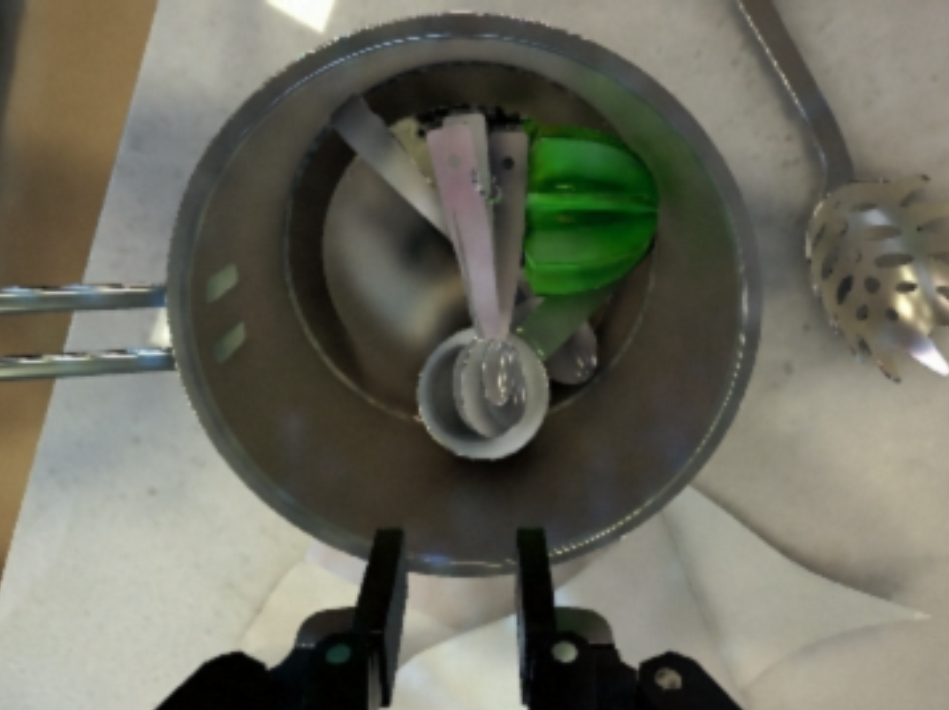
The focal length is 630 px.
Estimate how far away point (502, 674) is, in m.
0.323
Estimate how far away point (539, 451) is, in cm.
27.7
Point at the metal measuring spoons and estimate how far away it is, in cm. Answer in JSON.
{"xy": [470, 170], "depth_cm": 22.7}
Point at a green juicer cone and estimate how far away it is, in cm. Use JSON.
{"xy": [597, 170], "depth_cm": 21.9}
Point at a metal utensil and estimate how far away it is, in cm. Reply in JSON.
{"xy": [931, 308], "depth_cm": 27.4}
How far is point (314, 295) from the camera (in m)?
0.283
